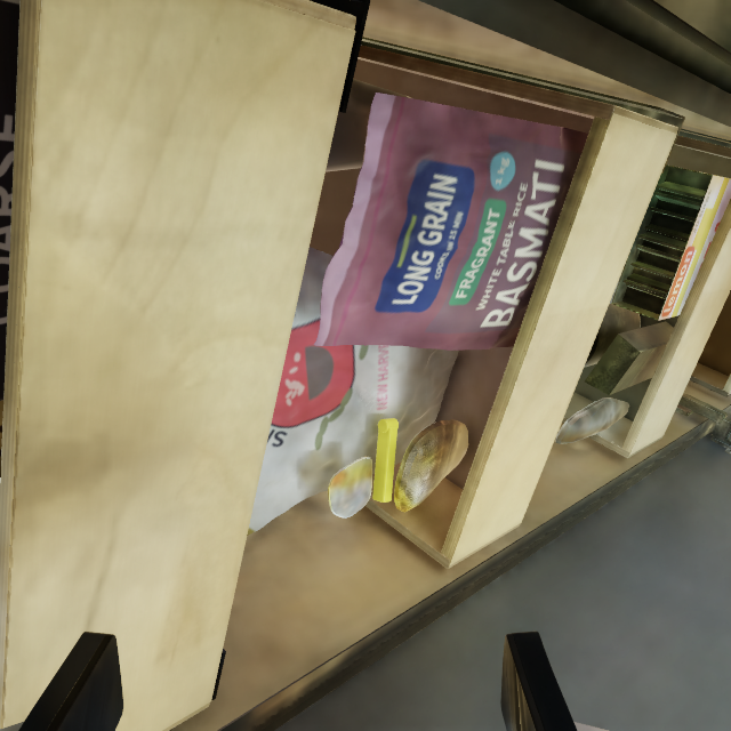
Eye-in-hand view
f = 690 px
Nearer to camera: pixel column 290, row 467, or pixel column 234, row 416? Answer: Pixel column 234, row 416.
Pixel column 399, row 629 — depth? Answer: 47.3 centimetres.
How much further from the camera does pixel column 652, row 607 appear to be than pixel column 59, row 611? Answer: 31.7 centimetres.
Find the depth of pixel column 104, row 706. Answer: 14.4 centimetres.
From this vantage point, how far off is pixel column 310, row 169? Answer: 24.3 centimetres.
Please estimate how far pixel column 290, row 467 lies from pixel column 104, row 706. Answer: 36.5 centimetres.
